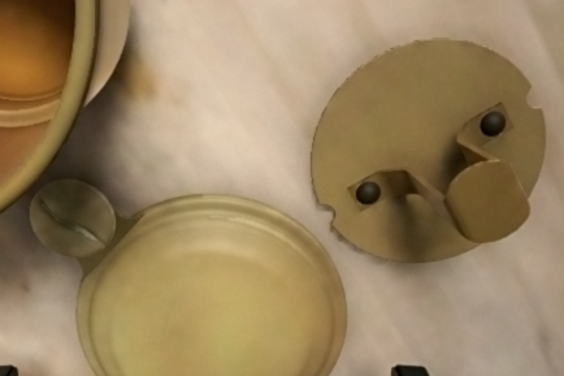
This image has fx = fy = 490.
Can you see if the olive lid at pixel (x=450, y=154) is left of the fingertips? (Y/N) N
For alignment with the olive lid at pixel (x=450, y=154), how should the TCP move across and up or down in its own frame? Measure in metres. right by 0.061, then up by 0.054
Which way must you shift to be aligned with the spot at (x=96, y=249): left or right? left
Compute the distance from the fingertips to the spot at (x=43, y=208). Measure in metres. 0.057
